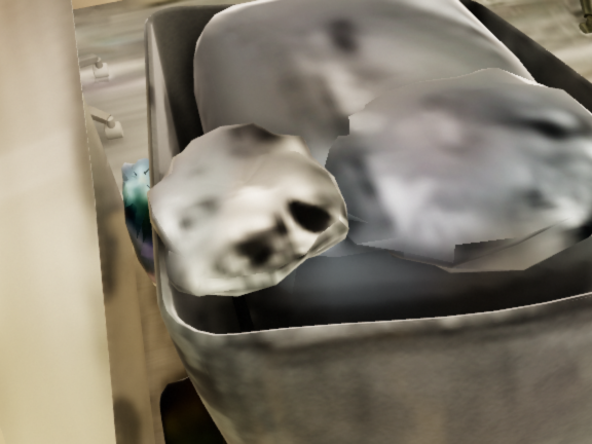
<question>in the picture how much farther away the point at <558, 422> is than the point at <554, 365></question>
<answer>4.7 cm</answer>
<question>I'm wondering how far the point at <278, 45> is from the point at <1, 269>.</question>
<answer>23.8 cm</answer>
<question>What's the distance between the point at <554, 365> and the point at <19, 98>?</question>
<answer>32.4 cm</answer>
